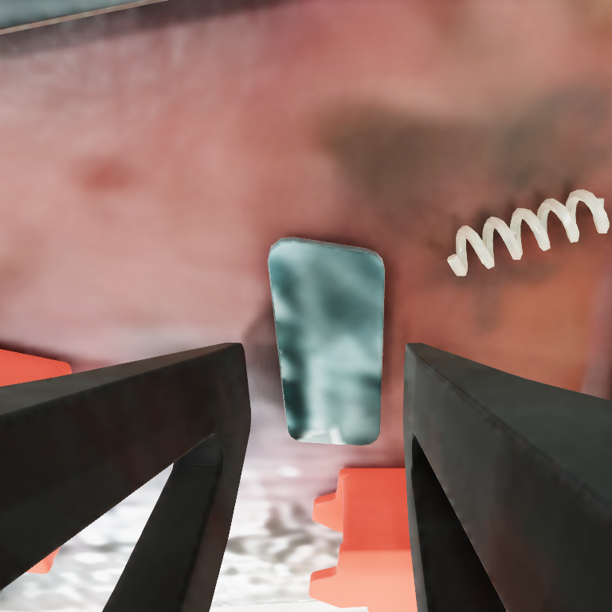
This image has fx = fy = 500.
> For my lab report, what is the width of the translucent teal plate in cm?
1.6 cm.
> what is distance of the spring to the camera
Give it in cm.
6.2 cm.
